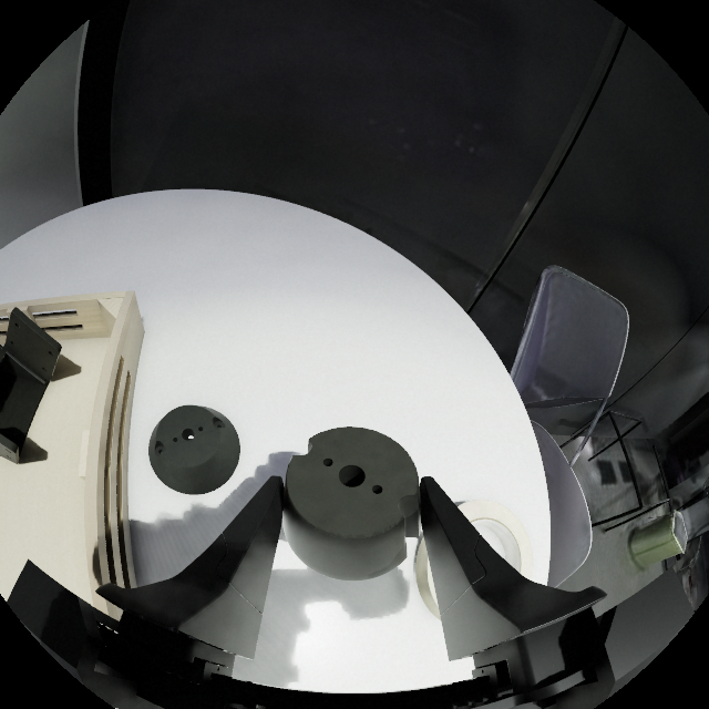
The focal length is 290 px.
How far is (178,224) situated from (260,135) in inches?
19.76

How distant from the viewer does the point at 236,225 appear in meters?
0.415

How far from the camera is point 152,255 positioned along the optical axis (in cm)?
31.3

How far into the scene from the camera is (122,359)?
7.04 inches

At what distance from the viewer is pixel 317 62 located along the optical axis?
1.610 ft

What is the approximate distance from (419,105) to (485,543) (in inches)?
34.27

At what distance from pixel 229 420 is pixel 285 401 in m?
0.051

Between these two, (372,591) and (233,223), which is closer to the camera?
(372,591)

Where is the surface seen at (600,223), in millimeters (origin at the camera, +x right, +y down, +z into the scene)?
(862, -459, 702)

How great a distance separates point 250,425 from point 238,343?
8.8 centimetres

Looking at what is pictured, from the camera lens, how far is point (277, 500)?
97mm

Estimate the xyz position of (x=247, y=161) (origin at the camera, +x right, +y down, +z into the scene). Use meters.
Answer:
(-0.319, -0.577, 0.709)

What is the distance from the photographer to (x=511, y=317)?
3.435ft

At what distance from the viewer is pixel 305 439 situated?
22.8 cm

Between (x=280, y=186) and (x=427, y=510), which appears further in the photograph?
(x=280, y=186)

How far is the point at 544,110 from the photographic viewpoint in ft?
1.600

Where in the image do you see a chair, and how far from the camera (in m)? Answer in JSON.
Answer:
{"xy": [562, 324], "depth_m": 0.431}

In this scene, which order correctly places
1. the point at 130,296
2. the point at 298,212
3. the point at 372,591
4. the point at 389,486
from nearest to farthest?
the point at 389,486 < the point at 372,591 < the point at 130,296 < the point at 298,212
